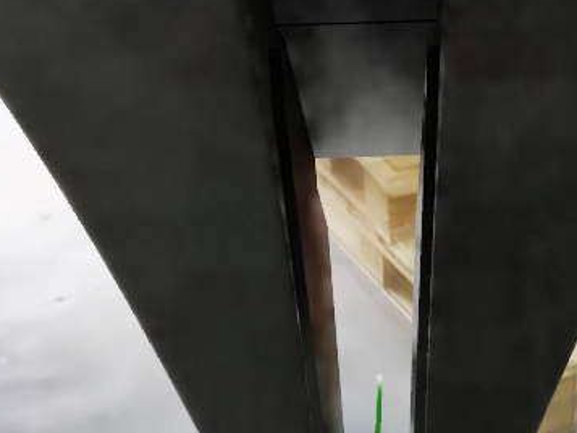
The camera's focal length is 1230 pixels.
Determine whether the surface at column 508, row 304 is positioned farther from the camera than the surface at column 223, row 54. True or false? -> true
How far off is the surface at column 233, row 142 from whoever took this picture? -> The surface at column 233, row 142 lies at roughly 9.2 centimeters from the camera.
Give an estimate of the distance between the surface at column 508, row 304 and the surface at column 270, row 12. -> Taking depth into account, the surface at column 508, row 304 and the surface at column 270, row 12 are 3.2 centimeters apart.
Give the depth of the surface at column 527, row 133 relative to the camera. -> Relative to the camera, the surface at column 527, row 133 sits at a depth of 9.0 centimeters.
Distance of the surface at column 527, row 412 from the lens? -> From the look of it, the surface at column 527, row 412 is 11.1 centimeters from the camera.
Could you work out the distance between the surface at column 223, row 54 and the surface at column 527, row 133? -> Taking depth into account, the surface at column 223, row 54 and the surface at column 527, row 133 are 2.4 centimeters apart.
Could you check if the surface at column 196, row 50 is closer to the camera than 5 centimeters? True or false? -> false
